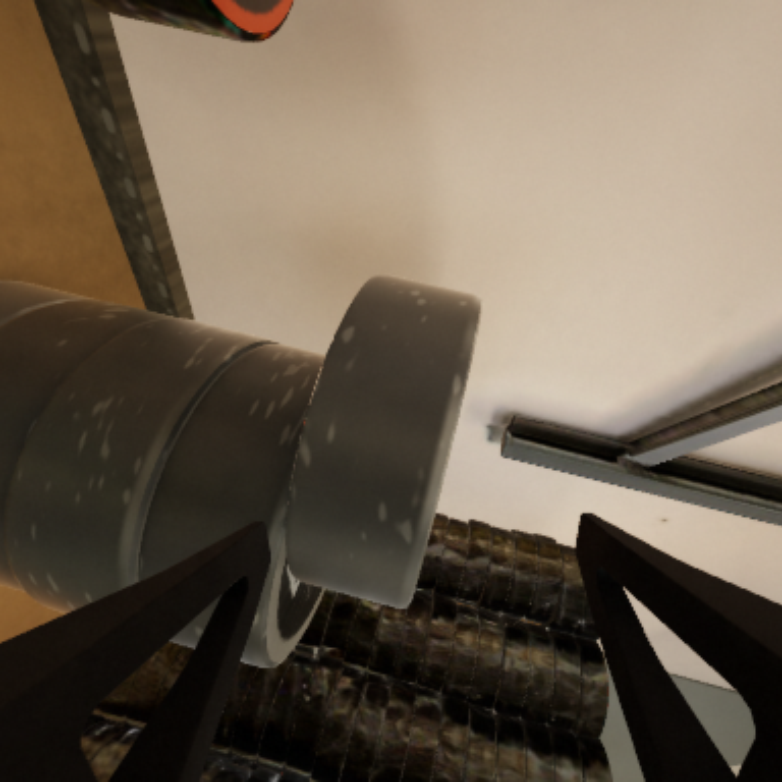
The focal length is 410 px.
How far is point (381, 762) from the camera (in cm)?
27.2
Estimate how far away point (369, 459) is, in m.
0.134
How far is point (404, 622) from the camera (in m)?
0.324
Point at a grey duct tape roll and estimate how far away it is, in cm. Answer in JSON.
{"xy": [365, 426], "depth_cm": 13.5}
